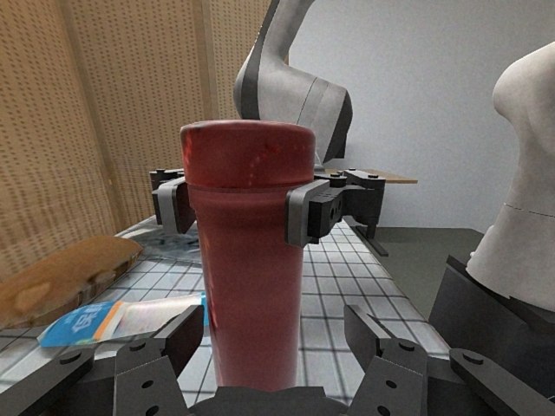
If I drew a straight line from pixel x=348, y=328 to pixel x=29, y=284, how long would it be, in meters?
Best guess: 0.385 m.
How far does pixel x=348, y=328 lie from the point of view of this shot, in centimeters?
About 10.5 cm from the camera.
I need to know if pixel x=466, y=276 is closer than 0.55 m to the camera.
Yes
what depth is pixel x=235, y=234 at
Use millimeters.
Estimated at 73 mm.
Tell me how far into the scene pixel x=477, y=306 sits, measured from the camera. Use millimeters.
About 336 mm.
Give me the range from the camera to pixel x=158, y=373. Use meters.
Somewhere near 0.050 m.
